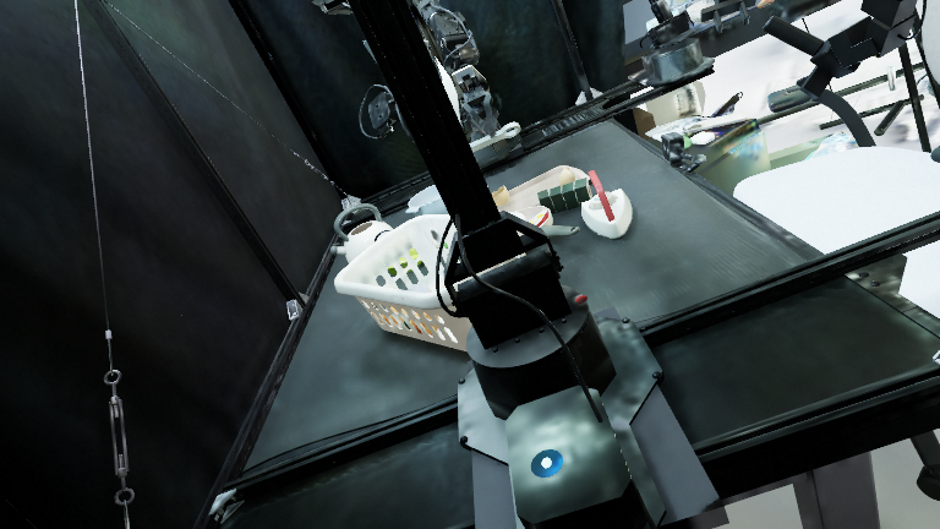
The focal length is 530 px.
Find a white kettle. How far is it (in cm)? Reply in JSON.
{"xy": [353, 240], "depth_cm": 110.2}
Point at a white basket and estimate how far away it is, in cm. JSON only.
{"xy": [376, 257], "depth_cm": 84.2}
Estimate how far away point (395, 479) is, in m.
0.554
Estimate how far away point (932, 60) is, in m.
1.071
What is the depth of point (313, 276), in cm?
118.3
